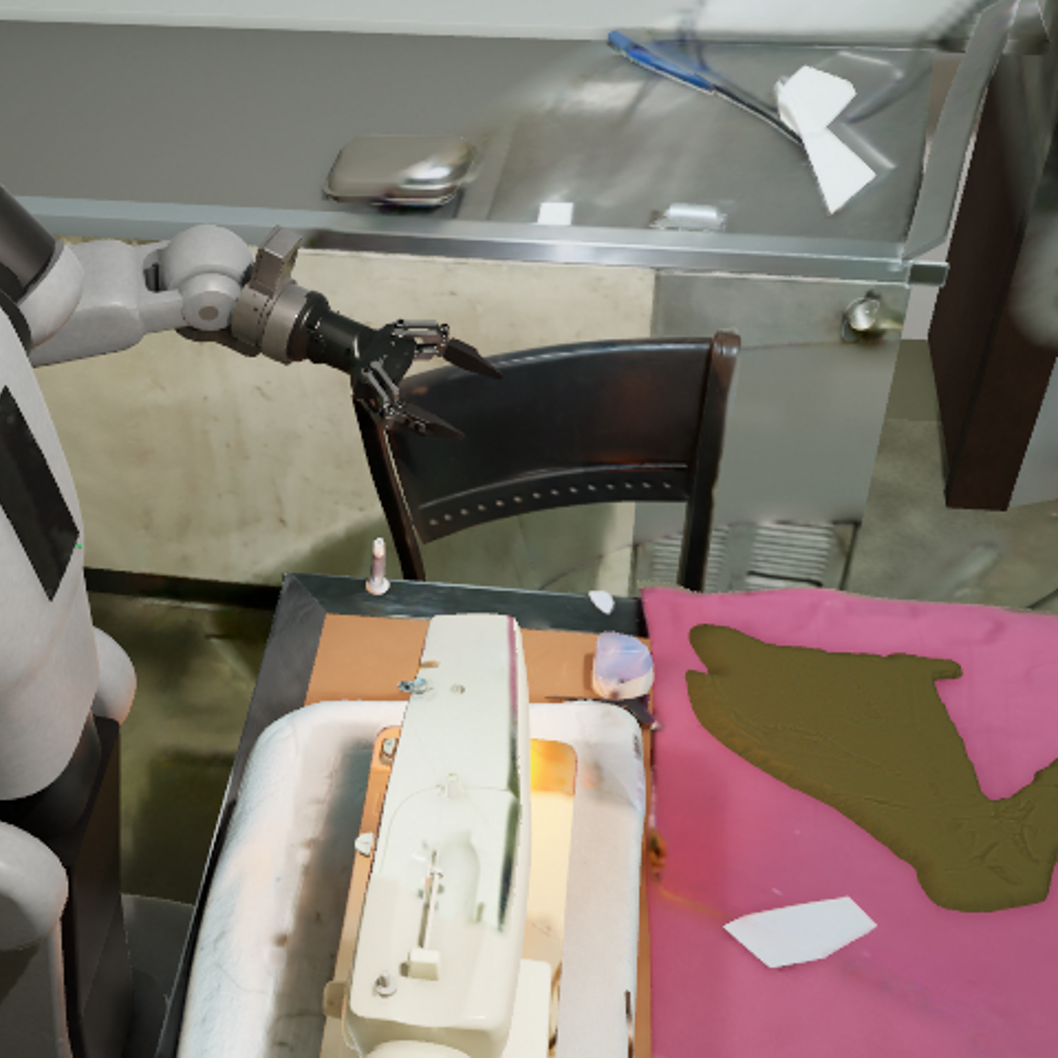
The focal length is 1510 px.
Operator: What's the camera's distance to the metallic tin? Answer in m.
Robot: 2.05 meters
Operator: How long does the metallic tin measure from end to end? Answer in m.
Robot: 0.19 meters
